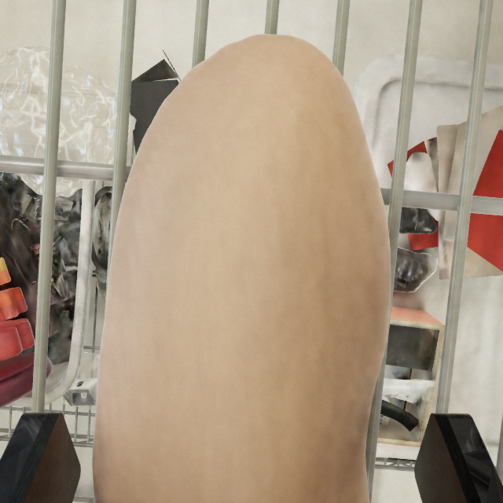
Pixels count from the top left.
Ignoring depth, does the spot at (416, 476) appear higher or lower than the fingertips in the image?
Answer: In the image, the spot at (416, 476) appears lower than the fingertips.
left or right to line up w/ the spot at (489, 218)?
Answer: It's right for the spot at (489, 218).
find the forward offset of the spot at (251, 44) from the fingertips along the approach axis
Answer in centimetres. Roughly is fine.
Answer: Roughly 2 cm.
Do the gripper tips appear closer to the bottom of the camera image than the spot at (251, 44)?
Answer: Yes.
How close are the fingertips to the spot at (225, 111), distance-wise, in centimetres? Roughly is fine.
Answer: That's about 7 cm.
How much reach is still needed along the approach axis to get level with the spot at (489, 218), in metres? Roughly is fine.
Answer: 0.24 m in the pointing direction.
